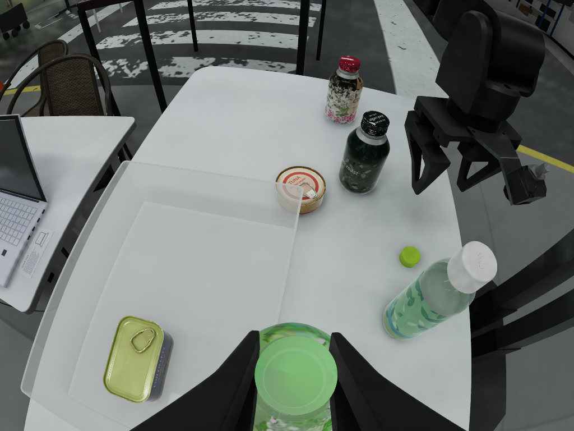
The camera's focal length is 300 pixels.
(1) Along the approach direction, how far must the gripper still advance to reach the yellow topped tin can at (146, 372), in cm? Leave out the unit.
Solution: 11.1
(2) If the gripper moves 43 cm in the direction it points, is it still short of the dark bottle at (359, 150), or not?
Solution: no
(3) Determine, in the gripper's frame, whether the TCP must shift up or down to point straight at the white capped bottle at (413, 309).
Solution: down
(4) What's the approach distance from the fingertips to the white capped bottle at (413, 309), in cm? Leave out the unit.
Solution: 14.5
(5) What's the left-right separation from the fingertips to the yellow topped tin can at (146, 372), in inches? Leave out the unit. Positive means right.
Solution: -6.2
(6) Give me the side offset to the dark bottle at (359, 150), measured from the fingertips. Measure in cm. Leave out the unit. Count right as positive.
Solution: 9.4
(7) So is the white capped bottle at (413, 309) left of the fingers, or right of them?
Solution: right
